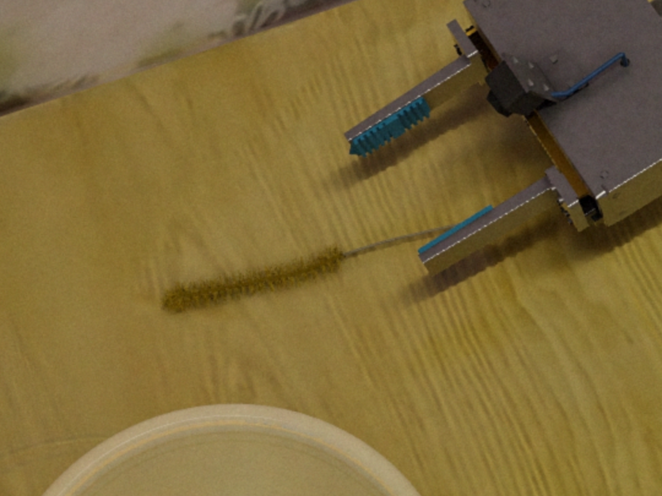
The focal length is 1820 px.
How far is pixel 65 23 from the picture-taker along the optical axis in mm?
1060

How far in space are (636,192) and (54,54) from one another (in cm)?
36.5

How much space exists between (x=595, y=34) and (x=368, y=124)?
0.437 feet

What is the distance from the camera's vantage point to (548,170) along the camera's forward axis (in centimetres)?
96.3

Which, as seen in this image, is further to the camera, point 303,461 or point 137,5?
point 137,5

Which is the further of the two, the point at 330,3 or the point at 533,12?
the point at 330,3

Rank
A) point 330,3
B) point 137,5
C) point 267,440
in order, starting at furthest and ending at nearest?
1. point 330,3
2. point 137,5
3. point 267,440

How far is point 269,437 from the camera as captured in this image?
0.928 meters

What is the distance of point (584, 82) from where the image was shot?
3.156 ft

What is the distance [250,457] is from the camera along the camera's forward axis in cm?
94.5

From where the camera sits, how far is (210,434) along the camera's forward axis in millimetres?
927

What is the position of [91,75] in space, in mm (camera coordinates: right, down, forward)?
(-149, -108, 1131)

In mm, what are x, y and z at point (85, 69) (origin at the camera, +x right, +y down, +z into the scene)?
(-152, -111, 1123)

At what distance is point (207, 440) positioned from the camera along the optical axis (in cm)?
93.1

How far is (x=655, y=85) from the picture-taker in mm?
959

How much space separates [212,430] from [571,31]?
28.9cm

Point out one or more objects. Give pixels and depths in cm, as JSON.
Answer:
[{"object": "tube brush", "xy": [177, 296], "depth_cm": 103.4}]

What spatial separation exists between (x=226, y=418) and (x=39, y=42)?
28.4 centimetres
